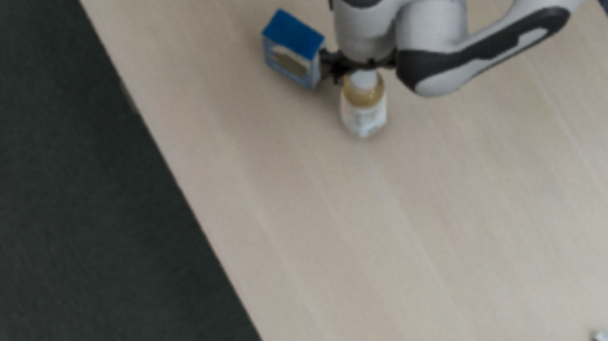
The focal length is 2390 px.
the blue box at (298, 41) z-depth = 352 centimetres.
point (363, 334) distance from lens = 351 centimetres.
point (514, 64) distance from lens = 365 centimetres.
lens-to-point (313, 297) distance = 353 centimetres.
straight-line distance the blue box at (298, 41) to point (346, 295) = 38 centimetres.
